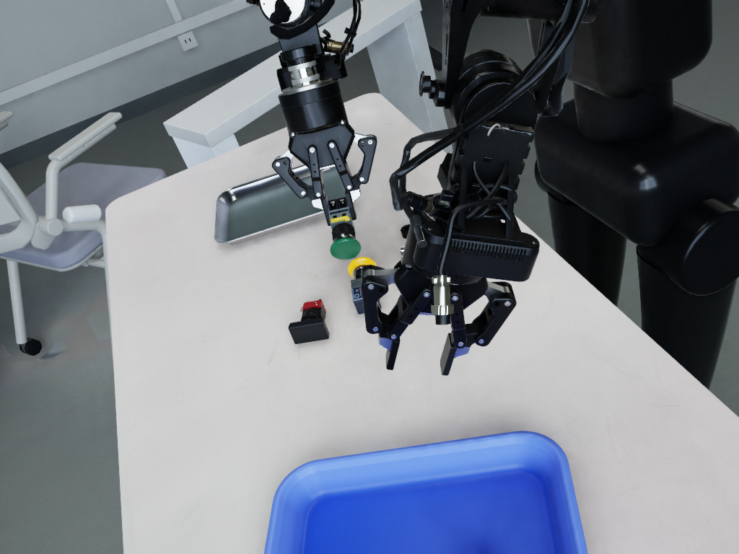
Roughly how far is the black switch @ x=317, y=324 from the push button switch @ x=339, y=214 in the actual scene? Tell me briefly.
About 142 millimetres apart.
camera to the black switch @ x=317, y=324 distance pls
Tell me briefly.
That's 889 millimetres.
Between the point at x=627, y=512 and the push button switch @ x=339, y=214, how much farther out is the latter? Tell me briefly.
By about 282 millimetres.
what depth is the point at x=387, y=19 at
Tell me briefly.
It's about 1946 millimetres away.
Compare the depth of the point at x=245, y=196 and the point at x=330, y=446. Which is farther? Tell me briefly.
the point at x=245, y=196
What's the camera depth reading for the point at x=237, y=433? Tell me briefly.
821 millimetres.
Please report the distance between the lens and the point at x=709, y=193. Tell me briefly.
The depth is 907 millimetres.
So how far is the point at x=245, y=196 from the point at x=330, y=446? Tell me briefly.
I get 621 millimetres.
